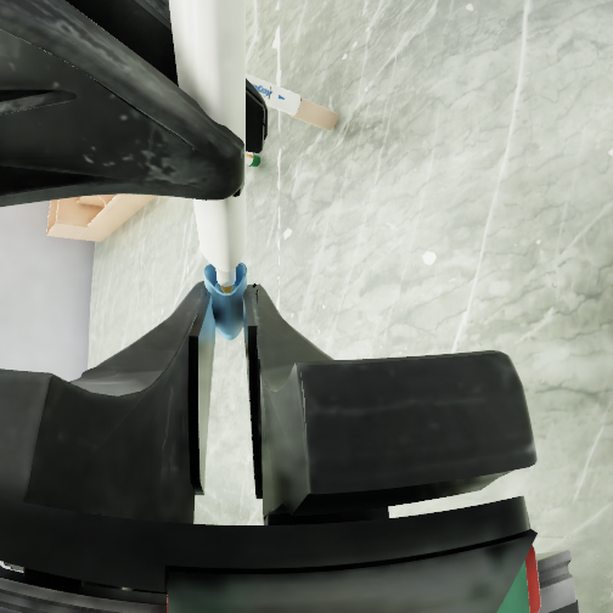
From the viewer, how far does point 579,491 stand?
0.478ft

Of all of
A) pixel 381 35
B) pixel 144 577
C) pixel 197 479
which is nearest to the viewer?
pixel 144 577

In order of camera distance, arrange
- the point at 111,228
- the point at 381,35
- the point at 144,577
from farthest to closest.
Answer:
the point at 111,228 > the point at 381,35 > the point at 144,577

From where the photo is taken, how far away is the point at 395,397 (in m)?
0.04

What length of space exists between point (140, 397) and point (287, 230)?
9.47 inches

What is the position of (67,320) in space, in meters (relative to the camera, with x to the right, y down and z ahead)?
(-0.397, 0.032, 0.681)

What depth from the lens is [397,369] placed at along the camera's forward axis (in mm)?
38

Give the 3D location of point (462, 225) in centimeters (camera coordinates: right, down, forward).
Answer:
(7.2, -3.5, 19.5)

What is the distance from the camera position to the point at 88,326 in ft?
2.31

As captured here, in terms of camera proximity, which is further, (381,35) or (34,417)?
(381,35)

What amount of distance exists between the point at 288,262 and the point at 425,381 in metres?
0.26

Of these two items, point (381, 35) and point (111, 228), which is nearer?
point (381, 35)

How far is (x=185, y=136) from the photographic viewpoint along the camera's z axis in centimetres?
7.3

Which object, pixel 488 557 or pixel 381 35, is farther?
pixel 381 35

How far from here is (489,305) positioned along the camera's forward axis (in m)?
0.18

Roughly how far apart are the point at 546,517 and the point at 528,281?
9.7 centimetres

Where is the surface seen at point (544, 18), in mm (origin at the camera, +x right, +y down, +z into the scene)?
(113, -124, 155)

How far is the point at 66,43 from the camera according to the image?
0.06 m

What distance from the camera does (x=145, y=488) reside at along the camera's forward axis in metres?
0.07

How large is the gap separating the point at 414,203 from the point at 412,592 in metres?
0.21

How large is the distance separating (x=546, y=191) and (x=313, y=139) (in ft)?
0.53

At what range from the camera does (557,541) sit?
0.15m

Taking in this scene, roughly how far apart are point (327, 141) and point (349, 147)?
0.02 metres
